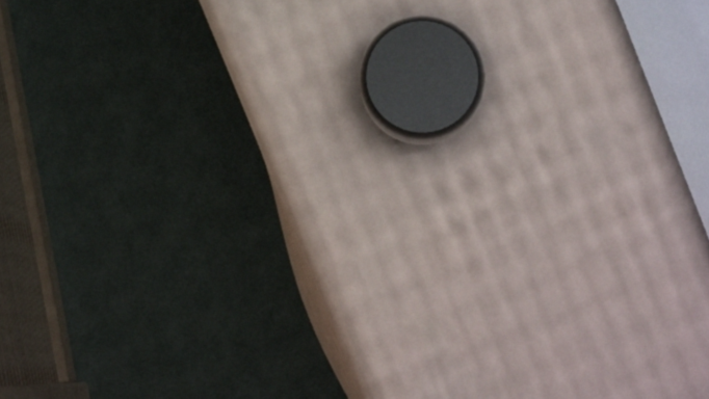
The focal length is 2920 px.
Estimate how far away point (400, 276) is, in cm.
85.1
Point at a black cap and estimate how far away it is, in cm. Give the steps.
Position in the image: (403, 96)
Edge pixels: (422, 14), (422, 144)
Size in pixels = 144 - 14 = 130 px
Real size ≈ 3.7 cm
Depth = focal length · real size / size in pixels = 2920 · 3.7 / 130 = 83.1 cm
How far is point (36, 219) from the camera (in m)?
1.504
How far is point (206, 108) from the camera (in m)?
1.578
